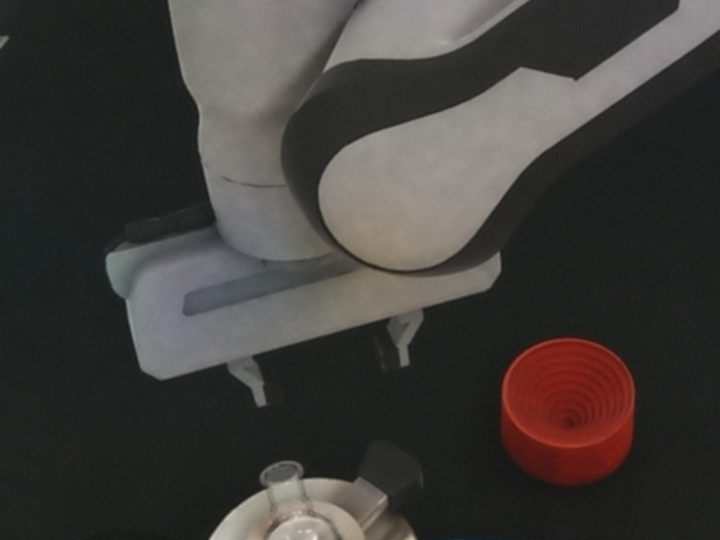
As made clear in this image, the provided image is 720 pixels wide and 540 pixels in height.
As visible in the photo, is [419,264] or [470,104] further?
[419,264]

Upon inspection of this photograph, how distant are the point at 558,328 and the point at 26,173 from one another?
49.6cm

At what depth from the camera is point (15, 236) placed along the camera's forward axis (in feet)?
4.084

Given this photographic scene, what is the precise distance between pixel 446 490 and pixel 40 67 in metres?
0.606

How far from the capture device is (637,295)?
114.9 centimetres

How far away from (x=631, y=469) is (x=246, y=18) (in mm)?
545

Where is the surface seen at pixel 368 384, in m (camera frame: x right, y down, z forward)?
(0.007, 0.088, 1.116)

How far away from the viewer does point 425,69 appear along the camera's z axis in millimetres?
550

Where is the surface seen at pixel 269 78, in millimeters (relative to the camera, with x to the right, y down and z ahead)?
(-40, -85, 650)

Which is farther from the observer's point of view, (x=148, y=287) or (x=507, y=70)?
(x=148, y=287)

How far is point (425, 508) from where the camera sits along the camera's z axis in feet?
3.419

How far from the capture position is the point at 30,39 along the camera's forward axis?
55.50 inches

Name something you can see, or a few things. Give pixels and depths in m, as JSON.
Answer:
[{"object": "red round flask stand", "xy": [582, 428], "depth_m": 1.058}]

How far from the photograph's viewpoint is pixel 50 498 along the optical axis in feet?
3.520

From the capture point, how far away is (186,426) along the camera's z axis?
110.4cm

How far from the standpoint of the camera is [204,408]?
1.113m

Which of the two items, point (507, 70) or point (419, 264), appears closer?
point (507, 70)

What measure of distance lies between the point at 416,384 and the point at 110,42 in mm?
505
